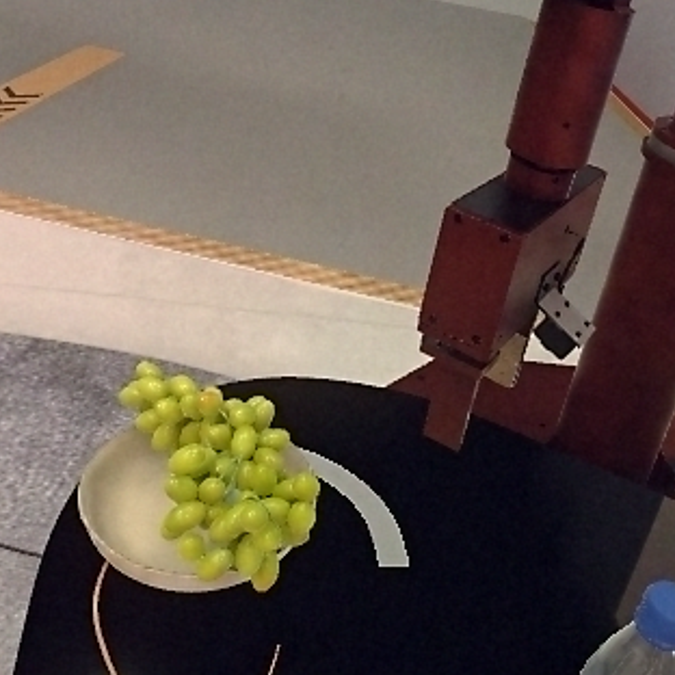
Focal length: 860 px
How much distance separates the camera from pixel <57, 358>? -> 159 cm.
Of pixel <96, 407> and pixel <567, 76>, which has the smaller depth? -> Pixel <567, 76>.
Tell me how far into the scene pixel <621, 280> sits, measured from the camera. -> 94 cm.
